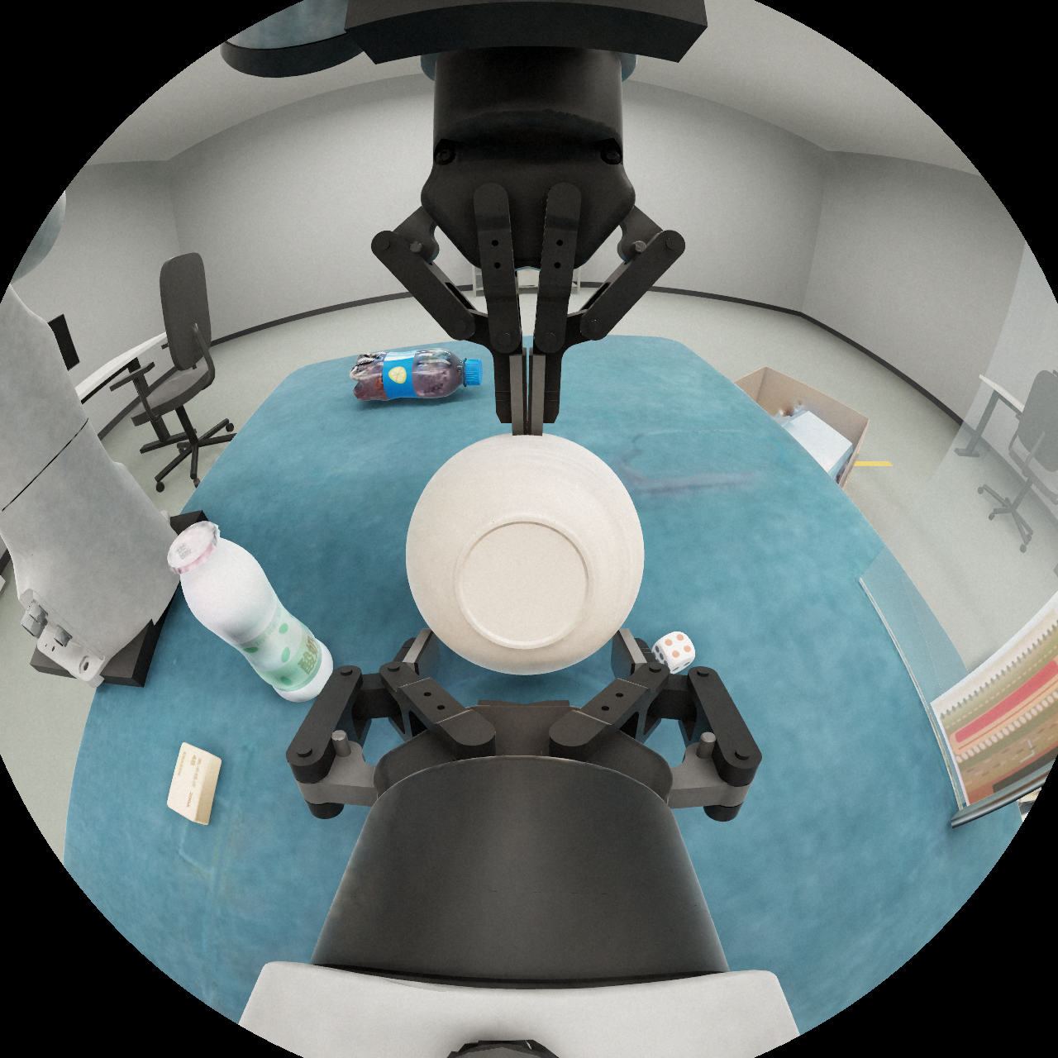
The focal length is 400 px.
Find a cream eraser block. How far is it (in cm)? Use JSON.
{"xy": [185, 784], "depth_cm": 12.2}
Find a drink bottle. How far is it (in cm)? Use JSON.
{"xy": [408, 372], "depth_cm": 38.7}
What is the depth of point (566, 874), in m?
0.039
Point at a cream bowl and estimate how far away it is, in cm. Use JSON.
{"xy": [515, 562], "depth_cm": 13.7}
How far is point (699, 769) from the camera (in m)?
0.093
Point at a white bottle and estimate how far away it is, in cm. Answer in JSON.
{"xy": [214, 584], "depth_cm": 11.8}
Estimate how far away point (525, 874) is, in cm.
3.9
